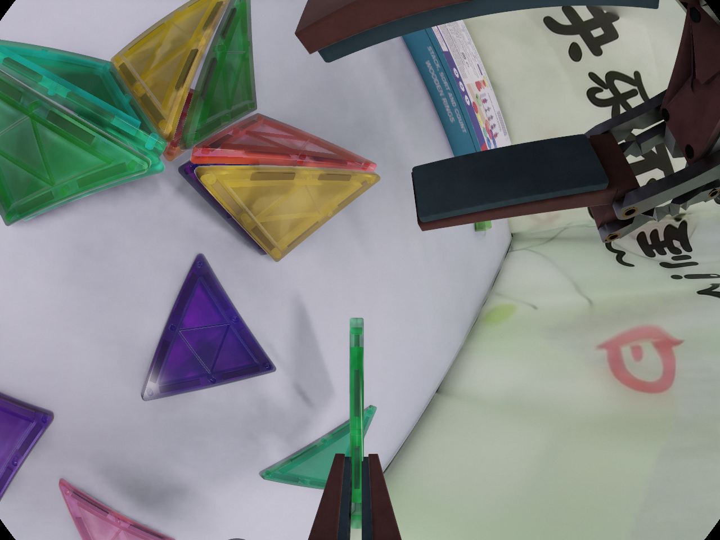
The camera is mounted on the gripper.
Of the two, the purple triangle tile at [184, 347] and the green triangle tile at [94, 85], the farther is the purple triangle tile.
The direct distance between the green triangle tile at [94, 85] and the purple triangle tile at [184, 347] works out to 113 mm.
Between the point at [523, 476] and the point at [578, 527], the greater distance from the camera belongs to the point at [523, 476].
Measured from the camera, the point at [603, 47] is 238 mm away.
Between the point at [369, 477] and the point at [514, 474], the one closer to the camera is the point at [369, 477].
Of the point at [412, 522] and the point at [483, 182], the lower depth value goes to the point at [483, 182].
